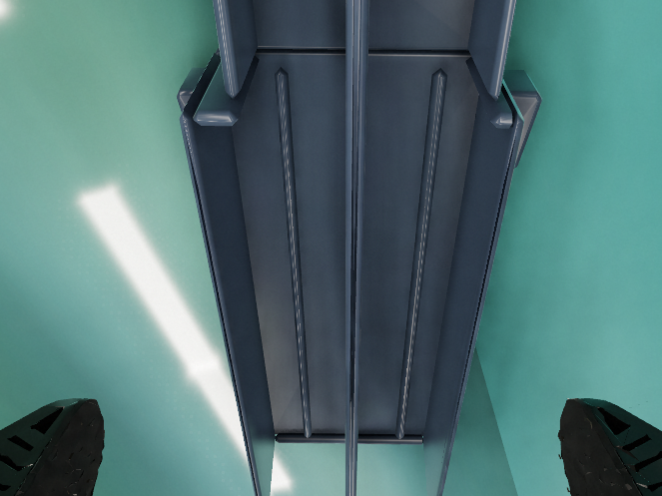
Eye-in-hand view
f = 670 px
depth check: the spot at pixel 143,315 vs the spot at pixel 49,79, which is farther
The spot at pixel 143,315.
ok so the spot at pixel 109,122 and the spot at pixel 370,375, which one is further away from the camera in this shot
The spot at pixel 370,375.
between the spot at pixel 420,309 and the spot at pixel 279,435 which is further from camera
The spot at pixel 279,435.
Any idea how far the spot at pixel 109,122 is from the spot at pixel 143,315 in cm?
4.7 centimeters.
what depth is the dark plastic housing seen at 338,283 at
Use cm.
13.8 centimeters.
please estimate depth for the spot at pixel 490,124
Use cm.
10.1 centimeters.
